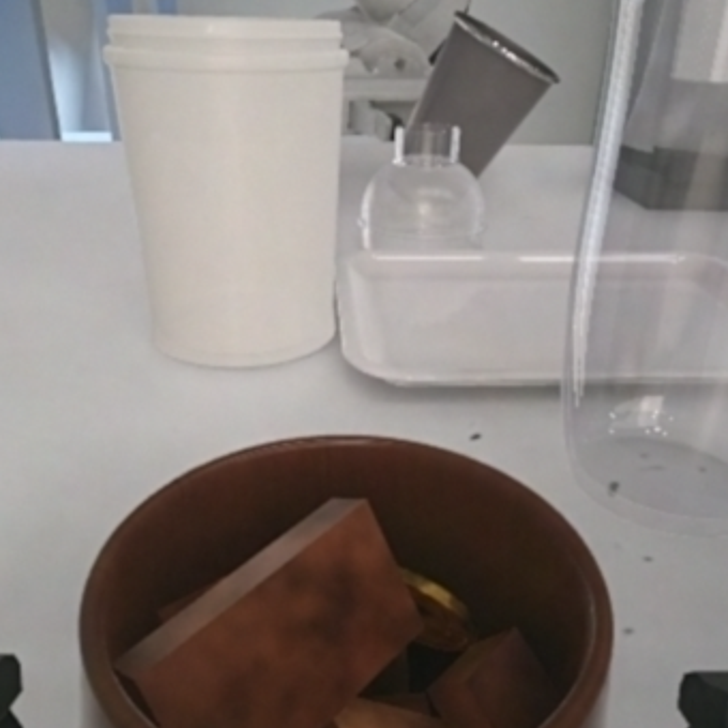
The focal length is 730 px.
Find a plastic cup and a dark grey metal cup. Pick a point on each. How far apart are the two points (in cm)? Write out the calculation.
Plastic cup: at (202, 88), depth ≈ 26.8 cm
Dark grey metal cup: at (495, 69), depth ≈ 48.4 cm
Difference in the image plane ≈ 18.1 cm
Depth difference = 48.4 - 26.8 = 21.6 cm
Straight-line distance = √(difference in the image plane² + depth difference²) = √(18.1² + 21.6²) = 28.2 cm
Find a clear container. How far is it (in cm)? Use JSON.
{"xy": [707, 236], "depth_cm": 17.8}
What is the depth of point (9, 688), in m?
0.084
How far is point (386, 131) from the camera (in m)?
0.555
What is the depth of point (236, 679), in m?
0.097
